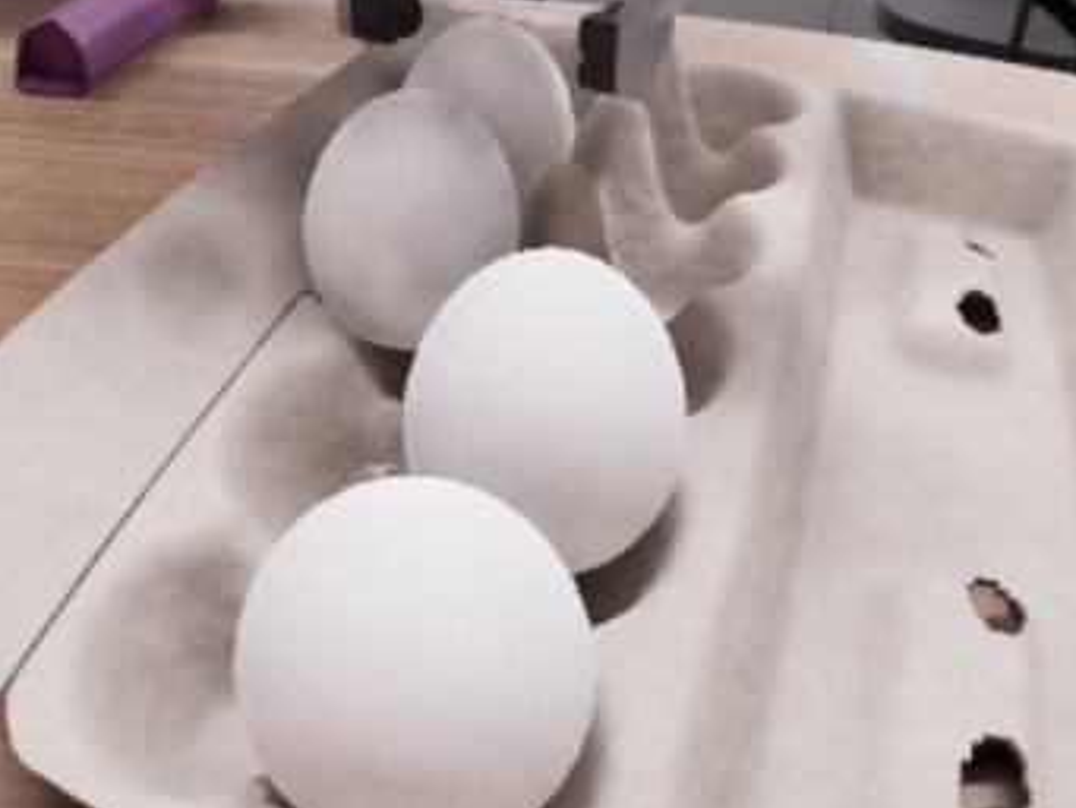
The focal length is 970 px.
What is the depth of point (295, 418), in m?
0.170
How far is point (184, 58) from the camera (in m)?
0.363
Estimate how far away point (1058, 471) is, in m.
0.217
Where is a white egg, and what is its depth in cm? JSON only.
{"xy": [421, 184], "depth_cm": 17.1}
